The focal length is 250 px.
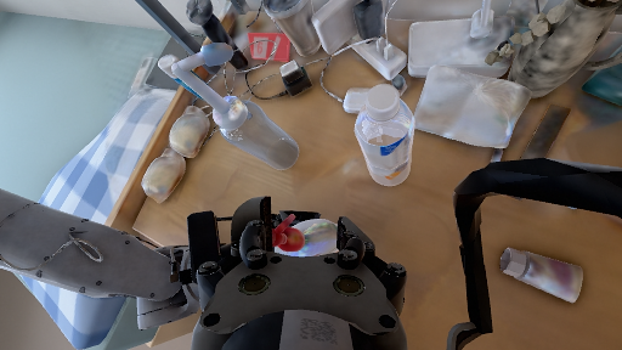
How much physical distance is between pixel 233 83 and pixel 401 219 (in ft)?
1.485

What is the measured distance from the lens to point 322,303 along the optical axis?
9.4 centimetres

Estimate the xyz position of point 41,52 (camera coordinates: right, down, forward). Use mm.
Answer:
(-1274, -578, 1196)

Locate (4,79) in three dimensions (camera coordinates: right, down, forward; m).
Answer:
(-1.505, -0.468, 1.239)

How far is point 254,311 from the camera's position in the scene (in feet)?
0.295

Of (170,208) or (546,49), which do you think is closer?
(546,49)

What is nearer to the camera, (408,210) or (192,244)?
(192,244)

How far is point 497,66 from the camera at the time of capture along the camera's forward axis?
14.46 inches

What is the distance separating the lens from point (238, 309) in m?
0.091

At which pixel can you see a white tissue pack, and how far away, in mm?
[451,109], 348 mm

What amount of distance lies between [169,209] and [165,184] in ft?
0.184

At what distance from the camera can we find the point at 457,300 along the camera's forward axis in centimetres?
33.2

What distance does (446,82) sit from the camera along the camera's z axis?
1.135 feet

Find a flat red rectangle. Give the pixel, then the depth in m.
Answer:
[284,48], 0.536 m

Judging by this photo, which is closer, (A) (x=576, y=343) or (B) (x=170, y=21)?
(A) (x=576, y=343)

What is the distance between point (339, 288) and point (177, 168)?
20.23 inches

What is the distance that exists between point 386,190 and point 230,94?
15.36 inches

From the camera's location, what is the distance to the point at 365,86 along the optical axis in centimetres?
45.9

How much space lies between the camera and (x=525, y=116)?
364 mm

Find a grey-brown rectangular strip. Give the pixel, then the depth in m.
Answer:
(536,147), 0.347 m

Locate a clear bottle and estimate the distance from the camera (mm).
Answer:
(390,140), 242 mm
